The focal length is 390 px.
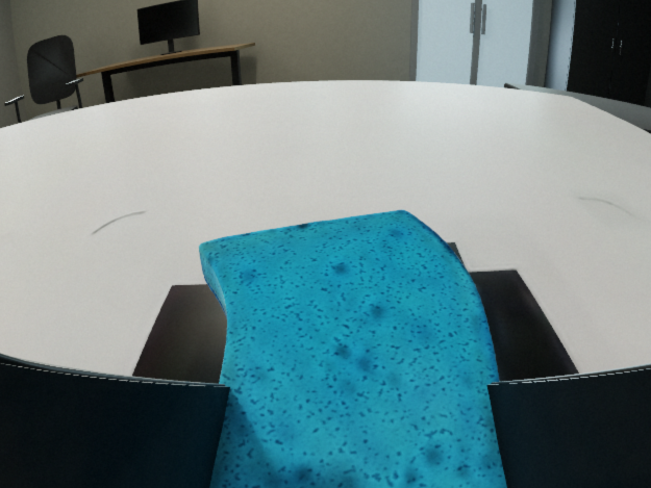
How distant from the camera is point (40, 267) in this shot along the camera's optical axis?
0.173 m

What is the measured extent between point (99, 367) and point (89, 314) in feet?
0.111

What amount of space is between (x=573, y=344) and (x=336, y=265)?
0.093 m

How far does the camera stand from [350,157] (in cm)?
28.6

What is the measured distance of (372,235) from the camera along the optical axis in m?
0.112

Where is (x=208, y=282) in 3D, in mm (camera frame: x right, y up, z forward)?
(-35, -11, 113)

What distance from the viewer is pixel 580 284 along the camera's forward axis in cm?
14.7

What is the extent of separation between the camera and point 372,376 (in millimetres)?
77

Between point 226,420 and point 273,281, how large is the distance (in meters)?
0.038

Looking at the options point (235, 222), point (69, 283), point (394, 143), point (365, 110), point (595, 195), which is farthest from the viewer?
point (365, 110)

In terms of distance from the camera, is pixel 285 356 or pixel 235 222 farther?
pixel 235 222

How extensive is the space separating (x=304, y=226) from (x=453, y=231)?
0.337ft

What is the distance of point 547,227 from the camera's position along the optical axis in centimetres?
19.0

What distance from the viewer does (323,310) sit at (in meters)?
0.091

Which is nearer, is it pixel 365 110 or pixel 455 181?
pixel 455 181

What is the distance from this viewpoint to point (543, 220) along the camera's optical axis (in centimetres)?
19.7

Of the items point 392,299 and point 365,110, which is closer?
point 392,299

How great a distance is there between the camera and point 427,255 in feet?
0.349

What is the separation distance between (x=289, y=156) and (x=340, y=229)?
0.629 feet

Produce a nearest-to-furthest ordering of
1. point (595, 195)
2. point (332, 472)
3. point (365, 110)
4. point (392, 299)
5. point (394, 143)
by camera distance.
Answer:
1. point (332, 472)
2. point (392, 299)
3. point (595, 195)
4. point (394, 143)
5. point (365, 110)

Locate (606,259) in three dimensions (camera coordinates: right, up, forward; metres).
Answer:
(0.142, -0.008, 0.161)

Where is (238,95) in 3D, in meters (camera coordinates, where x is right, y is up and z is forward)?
(-0.135, 0.226, 0.556)

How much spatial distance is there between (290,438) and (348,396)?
0.015m
